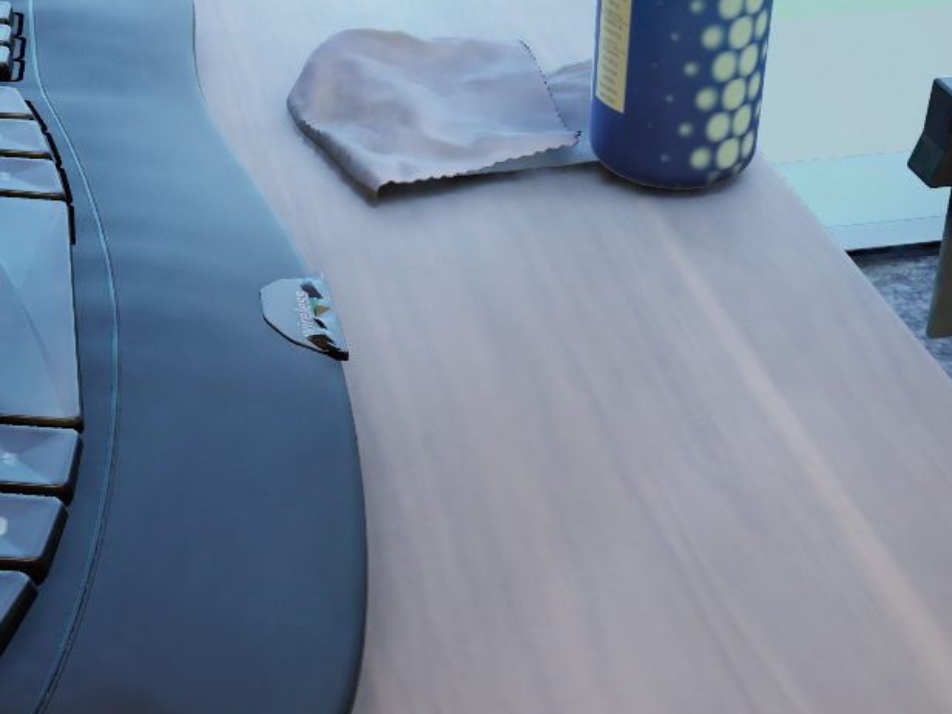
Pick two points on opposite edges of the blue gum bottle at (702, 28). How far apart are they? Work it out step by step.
Real size ~ 5.5 cm
Edges: (595, 22), (769, 33)
Size in the image = sqrt((769 - 595)**2 + (33 - 22)**2) = 174 px
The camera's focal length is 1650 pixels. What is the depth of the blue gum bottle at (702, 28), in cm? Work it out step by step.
Depth = focal length * real size / size in the image = 1650 * 5.5 / 174 = 52.2 cm
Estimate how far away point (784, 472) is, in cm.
42.3
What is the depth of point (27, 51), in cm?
58.8
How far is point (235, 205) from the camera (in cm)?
50.7
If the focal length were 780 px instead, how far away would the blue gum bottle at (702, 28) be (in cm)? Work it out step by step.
Depth = focal length * real size / size in the image = 780 * 5.5 / 174 = 24.7 cm
